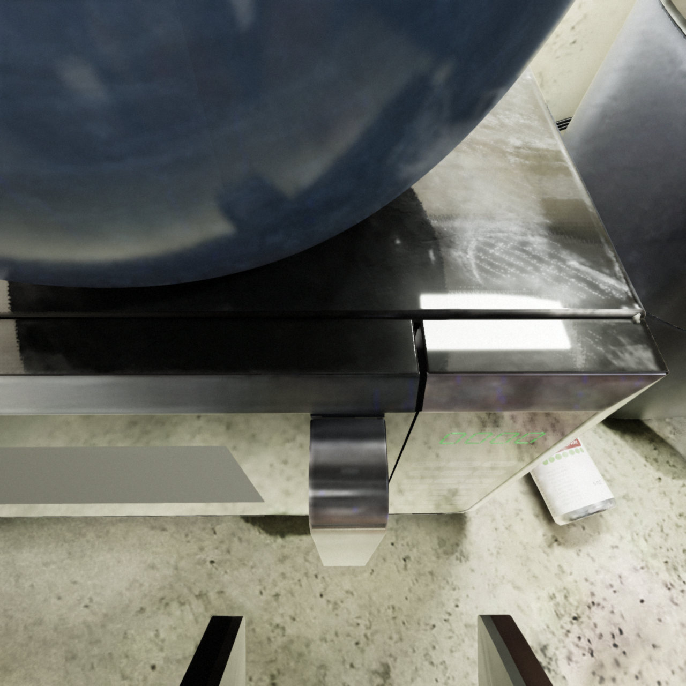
Query: please estimate depth for pixel 207,296
Result: 167 mm.
Query: 30 mm — is pixel 498,8 closer than that to the camera?
Result: No.
Query: Pixel 210,300 or pixel 468,129: which one is farther away from the camera?
Result: Pixel 210,300.
Query: If you measured straight from pixel 153,580 to pixel 207,296 with a ruler, what would you get?
Result: 312 mm.
